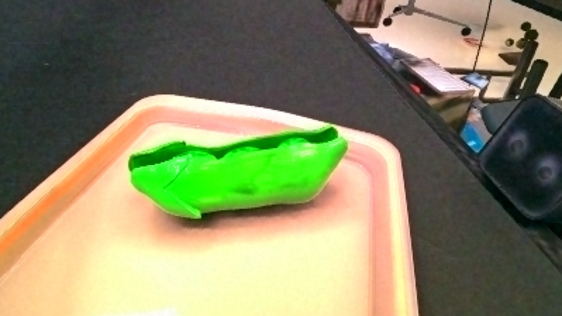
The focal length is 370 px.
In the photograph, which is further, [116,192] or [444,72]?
[444,72]

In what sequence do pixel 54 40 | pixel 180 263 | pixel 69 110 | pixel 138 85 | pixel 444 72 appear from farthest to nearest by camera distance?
1. pixel 444 72
2. pixel 54 40
3. pixel 138 85
4. pixel 69 110
5. pixel 180 263

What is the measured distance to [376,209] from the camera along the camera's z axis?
0.169 metres

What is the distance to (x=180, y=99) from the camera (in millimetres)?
214

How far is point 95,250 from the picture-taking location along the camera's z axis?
0.138 m

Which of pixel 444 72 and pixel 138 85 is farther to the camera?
pixel 444 72

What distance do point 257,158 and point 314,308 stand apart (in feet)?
0.190

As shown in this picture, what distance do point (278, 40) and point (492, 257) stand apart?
0.247 metres

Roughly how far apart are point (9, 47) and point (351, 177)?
0.274m

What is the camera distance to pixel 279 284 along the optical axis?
137mm

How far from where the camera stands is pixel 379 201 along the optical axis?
171mm

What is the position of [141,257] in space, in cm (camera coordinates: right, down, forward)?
(-5.3, 3.7, 13.8)

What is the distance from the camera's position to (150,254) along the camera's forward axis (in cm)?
14.0

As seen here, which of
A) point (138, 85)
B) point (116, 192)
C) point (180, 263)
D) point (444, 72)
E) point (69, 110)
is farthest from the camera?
point (444, 72)

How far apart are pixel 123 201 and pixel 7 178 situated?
0.190ft

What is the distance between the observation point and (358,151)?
0.197 m

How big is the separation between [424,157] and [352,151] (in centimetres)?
4.6

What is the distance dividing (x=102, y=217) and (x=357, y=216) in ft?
0.357

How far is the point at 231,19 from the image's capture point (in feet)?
1.217

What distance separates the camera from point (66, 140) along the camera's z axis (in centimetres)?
19.1

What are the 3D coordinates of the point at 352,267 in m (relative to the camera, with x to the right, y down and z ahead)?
(0.027, 0.042, 0.146)

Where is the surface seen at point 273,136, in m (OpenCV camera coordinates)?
(-0.003, -0.010, 0.157)

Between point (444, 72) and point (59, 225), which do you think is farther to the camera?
point (444, 72)
